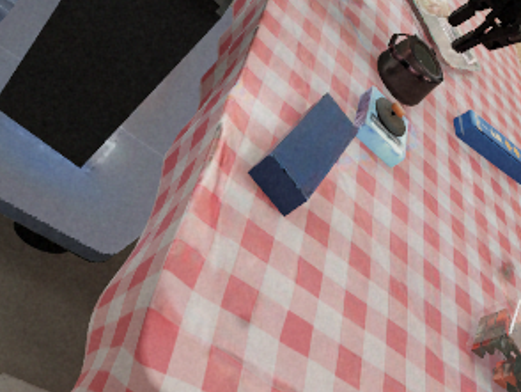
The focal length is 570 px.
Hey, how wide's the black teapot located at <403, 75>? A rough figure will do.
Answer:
9 cm
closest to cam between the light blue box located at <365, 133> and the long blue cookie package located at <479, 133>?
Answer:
the light blue box
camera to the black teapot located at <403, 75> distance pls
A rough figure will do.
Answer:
82 cm
